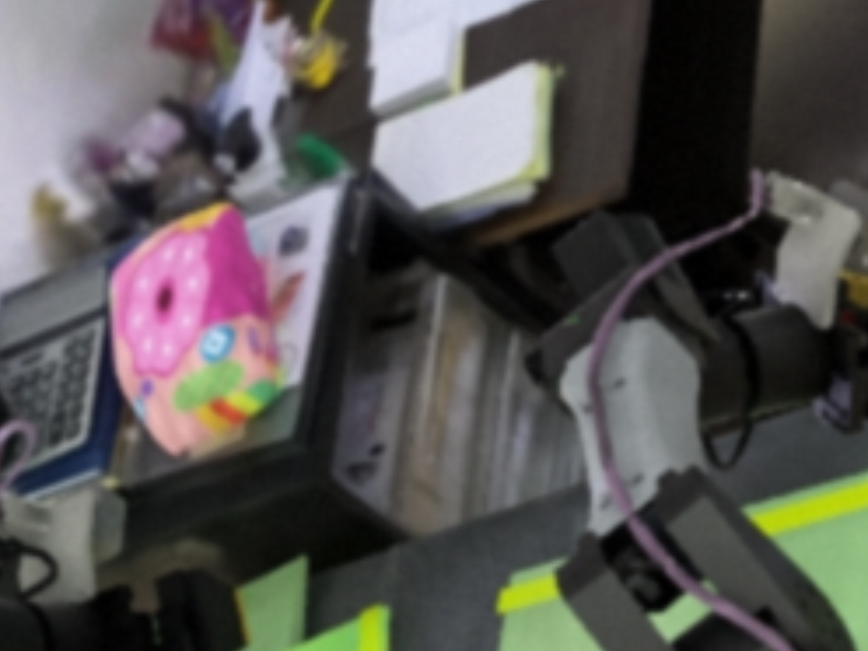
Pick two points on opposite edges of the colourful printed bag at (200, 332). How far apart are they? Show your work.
Physical size ≈ 12.8 cm
Edges: (115, 363), (268, 308)
Apparent size = sqrt((268 - 115)^2 + (363 - 308)^2) = 163 px
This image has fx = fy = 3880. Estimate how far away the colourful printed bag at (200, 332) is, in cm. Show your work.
Distance from the camera = focal length * physical size / apparent size = 3880 * 12.8 / 163 = 304.7 cm
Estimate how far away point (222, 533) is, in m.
2.882
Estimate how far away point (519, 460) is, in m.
3.024
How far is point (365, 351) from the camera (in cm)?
300.4
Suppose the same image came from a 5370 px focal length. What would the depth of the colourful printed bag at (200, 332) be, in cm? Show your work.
Distance from the camera = focal length * physical size / apparent size = 5370 * 12.8 / 163 = 421.7 cm
